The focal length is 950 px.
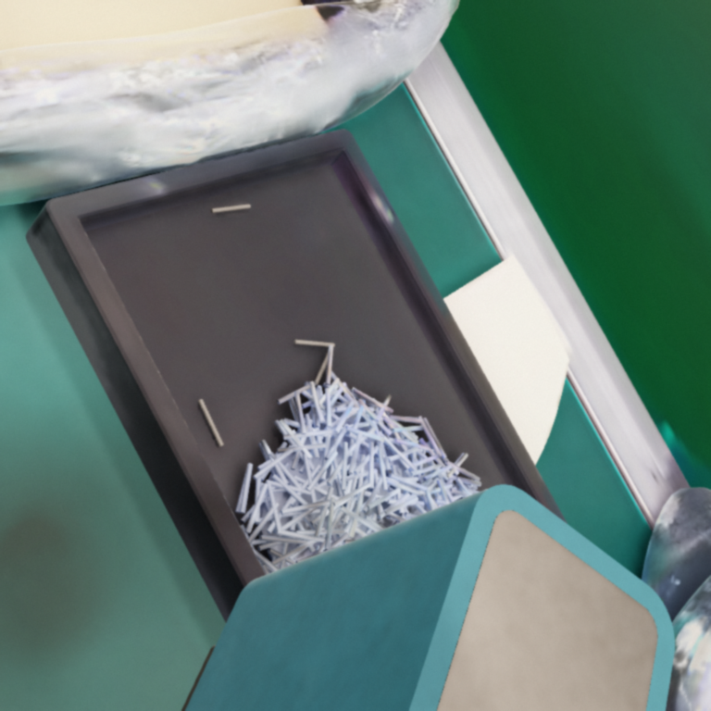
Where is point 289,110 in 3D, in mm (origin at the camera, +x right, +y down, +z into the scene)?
(-28, -104, 402)

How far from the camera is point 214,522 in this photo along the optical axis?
32.8 centimetres

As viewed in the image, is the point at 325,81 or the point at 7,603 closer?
the point at 7,603

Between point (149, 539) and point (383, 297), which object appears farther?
point (383, 297)

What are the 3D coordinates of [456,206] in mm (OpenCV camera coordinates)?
(53, -78, 499)

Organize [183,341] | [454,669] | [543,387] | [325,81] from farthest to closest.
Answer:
[543,387], [325,81], [183,341], [454,669]

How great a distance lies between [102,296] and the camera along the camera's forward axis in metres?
0.335

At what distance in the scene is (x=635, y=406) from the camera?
1.701 ft

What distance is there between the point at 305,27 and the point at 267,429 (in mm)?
178

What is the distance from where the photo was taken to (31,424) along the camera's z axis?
1.083 feet

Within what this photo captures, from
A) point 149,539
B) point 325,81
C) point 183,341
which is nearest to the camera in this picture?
point 149,539

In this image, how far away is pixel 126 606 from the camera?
32.6cm

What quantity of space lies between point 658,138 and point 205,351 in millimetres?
420

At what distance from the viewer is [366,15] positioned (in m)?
0.444

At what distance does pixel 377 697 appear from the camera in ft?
0.455

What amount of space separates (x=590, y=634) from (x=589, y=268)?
424 mm

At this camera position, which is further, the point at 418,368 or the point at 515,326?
the point at 515,326

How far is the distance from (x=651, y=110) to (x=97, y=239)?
0.449 metres

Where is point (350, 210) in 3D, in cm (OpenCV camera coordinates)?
(-0.2, -6.6, 43.6)

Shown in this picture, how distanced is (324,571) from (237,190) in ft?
0.825

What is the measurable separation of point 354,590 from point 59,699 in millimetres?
179

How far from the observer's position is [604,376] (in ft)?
1.683

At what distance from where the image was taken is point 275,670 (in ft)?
0.565
